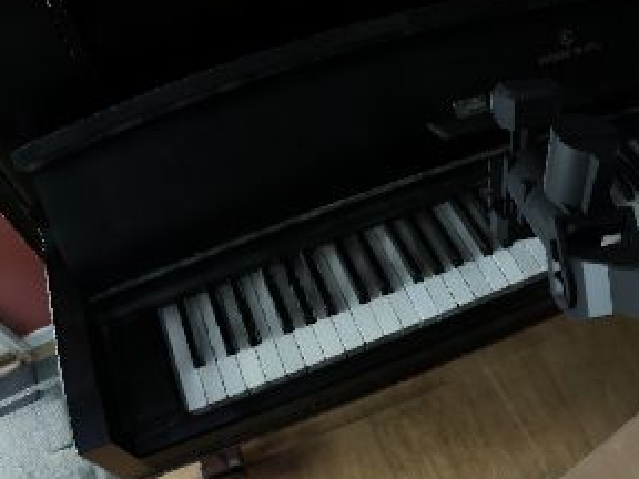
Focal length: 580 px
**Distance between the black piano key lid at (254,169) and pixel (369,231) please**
17.4 cm

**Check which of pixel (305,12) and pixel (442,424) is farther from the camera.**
pixel (442,424)

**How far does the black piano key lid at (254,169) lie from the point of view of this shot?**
65.0 cm

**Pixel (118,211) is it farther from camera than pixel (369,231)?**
no

